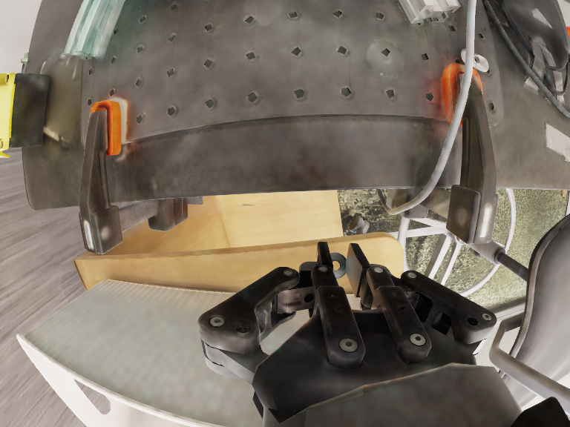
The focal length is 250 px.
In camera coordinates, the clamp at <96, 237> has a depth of 121 mm.
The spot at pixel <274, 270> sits 121 mm from the camera.
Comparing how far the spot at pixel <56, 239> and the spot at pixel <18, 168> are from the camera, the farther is the spot at pixel <56, 239>.
